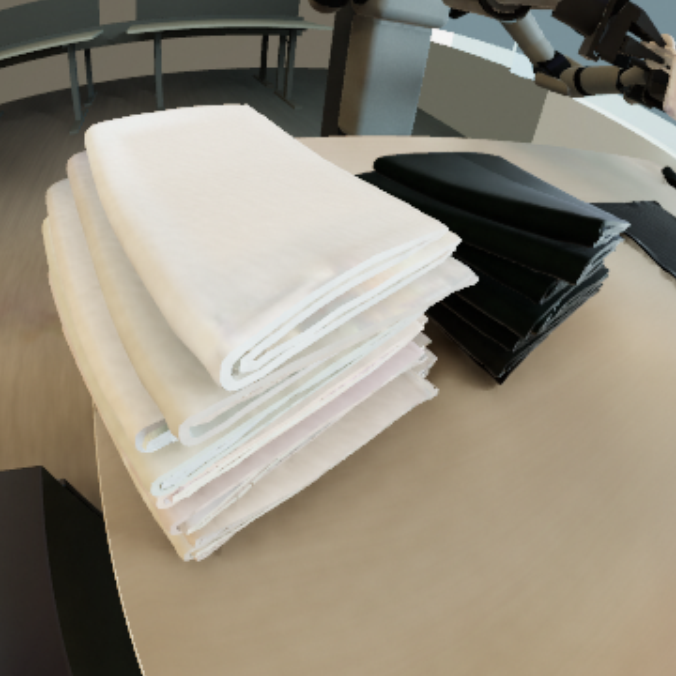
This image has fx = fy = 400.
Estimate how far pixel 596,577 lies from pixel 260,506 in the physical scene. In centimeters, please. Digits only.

18.2

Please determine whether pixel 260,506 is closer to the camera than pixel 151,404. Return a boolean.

False

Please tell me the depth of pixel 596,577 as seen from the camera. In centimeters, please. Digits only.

15.8

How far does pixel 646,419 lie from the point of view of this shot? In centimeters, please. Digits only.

23.4

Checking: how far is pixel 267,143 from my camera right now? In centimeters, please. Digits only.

18.5

